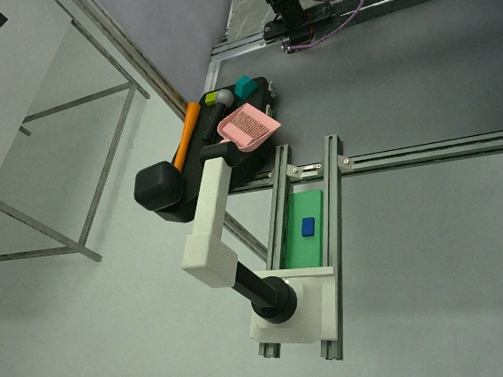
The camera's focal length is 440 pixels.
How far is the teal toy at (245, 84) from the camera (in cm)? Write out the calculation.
Physical size ≈ 5.5 cm
Endpoints: (236, 94), (251, 79)
Size in the image = sqrt((251 - 236)^2 + (94 - 79)^2) = 21 px
Distance from the camera = focal length * physical size / size in the image = 440 * 5.5 / 21 = 115.2 cm
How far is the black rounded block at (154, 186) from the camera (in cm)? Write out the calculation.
Physical size ≈ 11.7 cm
Endpoints: (133, 195), (181, 177)
Size in the image = sqrt((181 - 133)^2 + (195 - 177)^2) = 51 px
Distance from the camera = focal length * physical size / size in the image = 440 * 11.7 / 51 = 100.9 cm
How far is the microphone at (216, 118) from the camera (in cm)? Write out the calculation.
Physical size ≈ 14.3 cm
Endpoints: (208, 143), (227, 90)
Size in the image = sqrt((227 - 208)^2 + (143 - 90)^2) = 56 px
Distance from the camera = focal length * physical size / size in the image = 440 * 14.3 / 56 = 112.4 cm
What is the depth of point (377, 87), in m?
1.004
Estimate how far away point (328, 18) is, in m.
1.197
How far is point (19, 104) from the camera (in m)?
2.010
